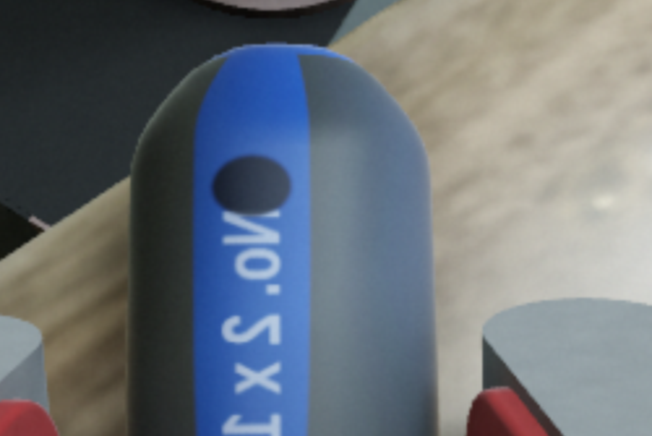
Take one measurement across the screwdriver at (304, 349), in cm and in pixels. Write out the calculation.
Actual span ≈ 3.0 cm
Edges: (125, 349), (438, 349)
Span in pixels = 438 - 125 = 313 px
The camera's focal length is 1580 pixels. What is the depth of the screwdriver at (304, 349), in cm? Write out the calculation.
Depth = focal length * actual span / span in pixels = 1580 * 3.0 / 313 = 15.1 cm
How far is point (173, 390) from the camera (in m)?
0.146
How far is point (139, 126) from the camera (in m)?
0.852
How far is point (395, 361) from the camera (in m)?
0.149
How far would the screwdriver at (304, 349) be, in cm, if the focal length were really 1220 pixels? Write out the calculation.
Depth = focal length * actual span / span in pixels = 1220 * 3.0 / 313 = 11.7 cm
